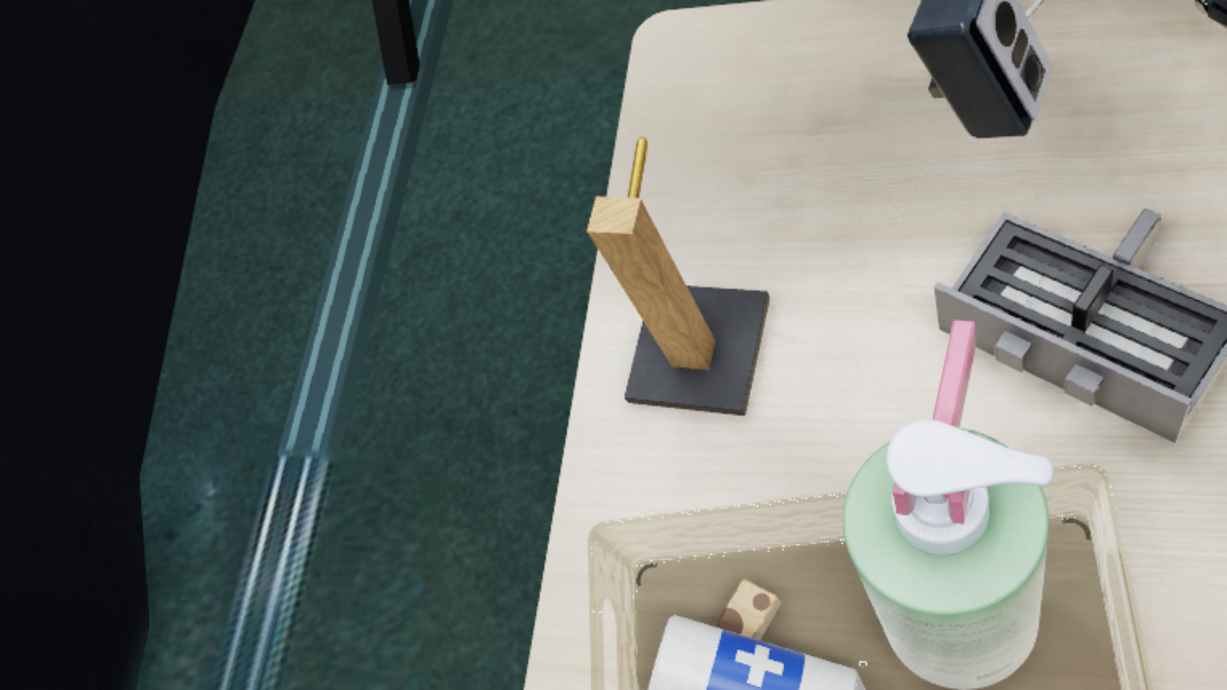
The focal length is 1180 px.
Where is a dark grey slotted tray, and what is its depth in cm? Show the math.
Location: (1104, 294)
Edges: (984, 252), (1213, 358)
Size in pixels = sqrt((1213 - 984)^2 + (358 - 252)^2) = 252 px
Physical size ≈ 13.1 cm
Distance = focal length * physical size / size in pixels = 1180 * 13.1 / 252 = 61.3 cm
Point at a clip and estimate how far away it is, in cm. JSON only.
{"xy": [962, 329], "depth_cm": 44.1}
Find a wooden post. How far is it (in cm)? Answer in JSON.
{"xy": [704, 332], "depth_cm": 70.0}
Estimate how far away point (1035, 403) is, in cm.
65.5
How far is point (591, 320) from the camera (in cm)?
76.9
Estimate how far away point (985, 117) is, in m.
0.486
